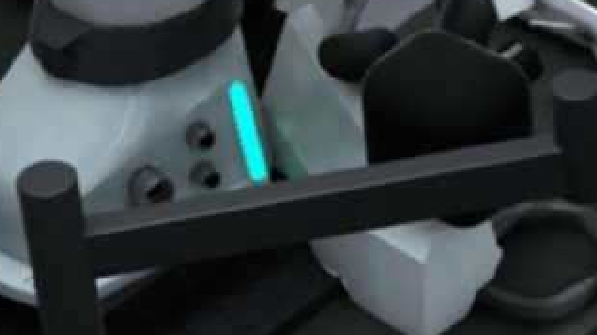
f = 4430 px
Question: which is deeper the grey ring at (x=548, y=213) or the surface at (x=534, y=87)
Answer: The surface at (x=534, y=87).

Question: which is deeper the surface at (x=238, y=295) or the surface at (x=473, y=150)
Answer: The surface at (x=238, y=295).

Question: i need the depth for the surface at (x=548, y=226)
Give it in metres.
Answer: 2.74 m.

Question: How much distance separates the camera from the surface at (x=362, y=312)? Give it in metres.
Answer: 2.69 m.

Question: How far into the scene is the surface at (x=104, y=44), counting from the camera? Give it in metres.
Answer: 2.61 m.

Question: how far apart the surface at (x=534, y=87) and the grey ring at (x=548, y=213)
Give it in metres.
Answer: 1.59 m.

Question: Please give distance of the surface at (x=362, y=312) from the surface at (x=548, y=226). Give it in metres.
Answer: 0.14 m.

